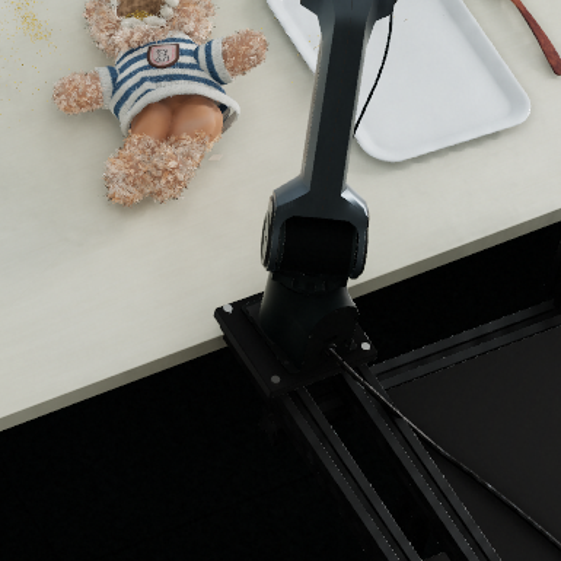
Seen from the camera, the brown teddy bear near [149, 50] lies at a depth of 4.52 m.
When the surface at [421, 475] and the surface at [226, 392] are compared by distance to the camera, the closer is the surface at [421, 475].
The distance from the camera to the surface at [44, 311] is 4.39 m.
